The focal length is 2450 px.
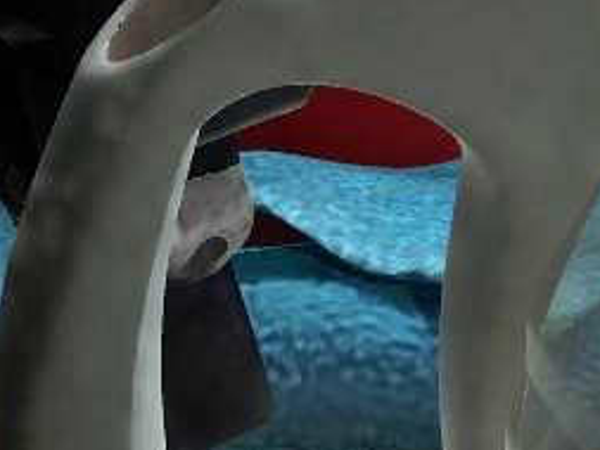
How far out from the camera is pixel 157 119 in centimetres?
23.0

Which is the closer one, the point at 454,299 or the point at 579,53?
the point at 579,53

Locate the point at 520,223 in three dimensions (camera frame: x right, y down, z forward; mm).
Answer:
(21, 0, 234)

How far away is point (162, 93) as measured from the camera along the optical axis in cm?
22.9

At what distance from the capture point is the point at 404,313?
46.2 cm

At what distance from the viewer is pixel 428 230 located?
48.4cm

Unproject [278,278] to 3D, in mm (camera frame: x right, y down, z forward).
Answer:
(-4, 10, 477)

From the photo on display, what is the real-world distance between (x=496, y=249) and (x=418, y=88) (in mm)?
19

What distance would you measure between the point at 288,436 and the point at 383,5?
0.25m

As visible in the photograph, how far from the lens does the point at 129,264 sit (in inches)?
9.39

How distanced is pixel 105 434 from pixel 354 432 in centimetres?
21.6

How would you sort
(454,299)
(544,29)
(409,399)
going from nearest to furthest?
(544,29) < (454,299) < (409,399)

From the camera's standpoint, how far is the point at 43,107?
339mm

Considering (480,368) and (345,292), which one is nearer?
(480,368)

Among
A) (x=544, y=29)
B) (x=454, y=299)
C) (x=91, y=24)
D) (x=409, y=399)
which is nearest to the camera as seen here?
(x=544, y=29)

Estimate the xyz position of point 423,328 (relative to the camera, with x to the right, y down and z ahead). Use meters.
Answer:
(0.023, 0.019, 0.462)

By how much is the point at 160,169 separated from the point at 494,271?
34 mm

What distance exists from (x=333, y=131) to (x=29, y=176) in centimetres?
18.8

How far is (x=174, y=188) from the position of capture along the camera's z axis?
236mm

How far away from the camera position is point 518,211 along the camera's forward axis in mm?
233

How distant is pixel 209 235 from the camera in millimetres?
342

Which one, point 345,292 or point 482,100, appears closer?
point 482,100
